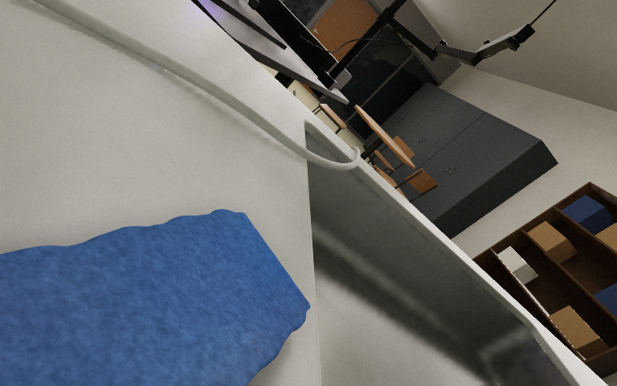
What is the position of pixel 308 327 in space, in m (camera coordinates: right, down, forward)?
(0.000, 0.061, 0.138)

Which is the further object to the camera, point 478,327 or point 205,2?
point 478,327

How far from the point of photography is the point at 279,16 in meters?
1.216

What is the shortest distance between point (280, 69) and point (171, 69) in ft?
1.934

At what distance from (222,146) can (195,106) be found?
3.8 centimetres

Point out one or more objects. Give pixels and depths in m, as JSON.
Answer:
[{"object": "white cord", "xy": [95, 26], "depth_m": 0.174}]

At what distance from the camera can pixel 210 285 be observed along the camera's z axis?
90 millimetres

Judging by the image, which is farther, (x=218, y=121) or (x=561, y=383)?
(x=561, y=383)

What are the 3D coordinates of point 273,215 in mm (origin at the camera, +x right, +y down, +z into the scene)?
(-21, 13, 185)

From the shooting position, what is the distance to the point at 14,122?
102mm

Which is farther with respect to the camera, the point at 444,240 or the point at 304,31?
the point at 304,31

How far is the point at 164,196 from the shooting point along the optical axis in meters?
0.129

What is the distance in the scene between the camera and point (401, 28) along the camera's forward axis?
102.5 centimetres

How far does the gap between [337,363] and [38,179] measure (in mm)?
357

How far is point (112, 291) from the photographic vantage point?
69mm

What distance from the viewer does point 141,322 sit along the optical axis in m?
0.069

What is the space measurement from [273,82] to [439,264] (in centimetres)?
45.4

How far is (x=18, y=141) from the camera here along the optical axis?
9.9 centimetres
